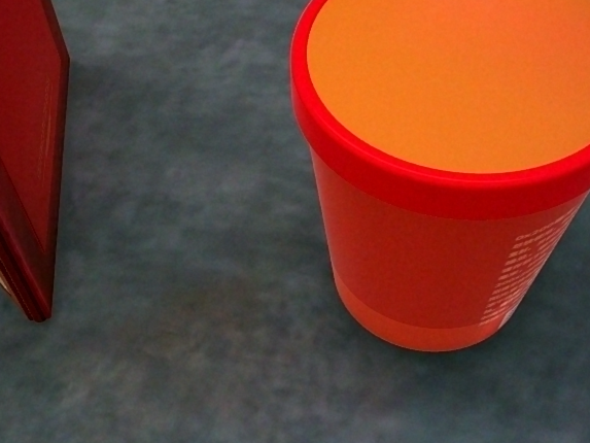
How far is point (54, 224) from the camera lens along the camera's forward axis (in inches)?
15.96

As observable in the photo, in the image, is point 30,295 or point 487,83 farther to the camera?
point 30,295

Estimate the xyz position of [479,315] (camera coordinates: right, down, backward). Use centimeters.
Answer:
(6.8, 3.5, -34.1)

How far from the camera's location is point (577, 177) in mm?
265

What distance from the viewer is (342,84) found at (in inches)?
11.17

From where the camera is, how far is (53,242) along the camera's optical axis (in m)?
0.40

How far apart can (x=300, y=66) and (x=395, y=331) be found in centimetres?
12.1

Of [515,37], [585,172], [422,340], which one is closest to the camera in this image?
[585,172]

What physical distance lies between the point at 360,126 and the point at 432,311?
0.301 ft

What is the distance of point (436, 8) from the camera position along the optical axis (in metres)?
0.30

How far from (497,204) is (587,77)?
5.2cm

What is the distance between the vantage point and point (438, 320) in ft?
1.12

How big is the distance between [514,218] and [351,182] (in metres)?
0.05

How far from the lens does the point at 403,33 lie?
29.7 cm

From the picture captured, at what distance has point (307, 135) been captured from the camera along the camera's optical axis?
288mm

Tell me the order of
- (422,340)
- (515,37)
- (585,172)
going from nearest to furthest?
(585,172)
(515,37)
(422,340)

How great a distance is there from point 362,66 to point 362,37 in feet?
0.04

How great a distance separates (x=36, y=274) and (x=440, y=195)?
183 millimetres

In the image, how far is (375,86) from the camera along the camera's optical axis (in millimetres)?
283

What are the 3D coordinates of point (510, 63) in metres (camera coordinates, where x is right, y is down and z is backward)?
(0.066, -0.049, -0.288)

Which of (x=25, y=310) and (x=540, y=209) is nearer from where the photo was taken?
(x=540, y=209)

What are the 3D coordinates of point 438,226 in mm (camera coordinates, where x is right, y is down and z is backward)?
(44, 1, -282)

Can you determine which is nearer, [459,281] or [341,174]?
[341,174]
